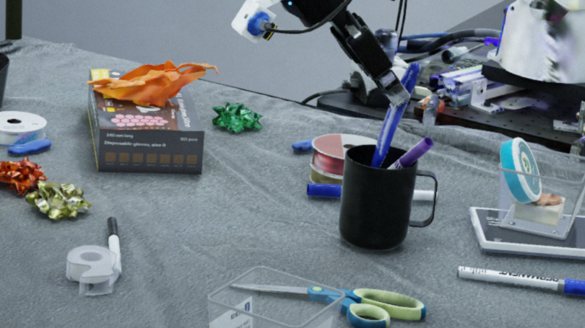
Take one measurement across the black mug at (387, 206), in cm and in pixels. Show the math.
True size ≈ 12.4 cm
Edge pixels: (383, 250), (393, 147)
Apparent size = √((393 − 383)² + (250 − 147)²) = 103 px
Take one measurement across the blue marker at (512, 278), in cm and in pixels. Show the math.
True size ≈ 11.7 cm
Edge pixels: (457, 272), (564, 285)
Apparent size = √((564 − 457)² + (285 − 272)²) = 108 px
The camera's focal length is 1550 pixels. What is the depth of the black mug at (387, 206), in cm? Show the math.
Depth = focal length × true size / apparent size = 1550 × 12.4 / 103 = 186.6 cm
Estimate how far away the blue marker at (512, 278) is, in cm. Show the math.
Depth = focal length × true size / apparent size = 1550 × 11.7 / 108 = 167.9 cm
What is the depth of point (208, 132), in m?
2.099
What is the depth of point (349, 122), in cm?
219.0
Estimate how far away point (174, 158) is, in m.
1.927
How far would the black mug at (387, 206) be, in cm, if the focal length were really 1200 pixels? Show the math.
Depth = focal length × true size / apparent size = 1200 × 12.4 / 103 = 144.5 cm
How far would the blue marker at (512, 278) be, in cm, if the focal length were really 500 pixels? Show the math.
Depth = focal length × true size / apparent size = 500 × 11.7 / 108 = 54.2 cm
